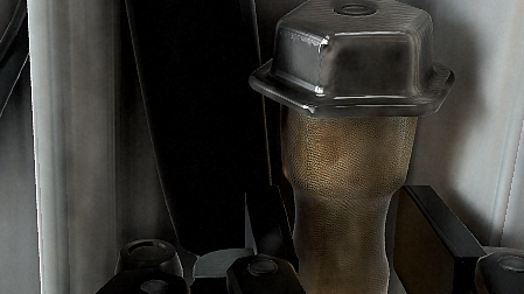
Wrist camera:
How far left or right of the fingertips is the spot at pixel (123,183)?
A) right: 52 millimetres
B) left: 52 millimetres
B
Approach-axis distance from fingertips to the spot at pixel (123,183), please.
A) 22 millimetres
B) 42 millimetres
A
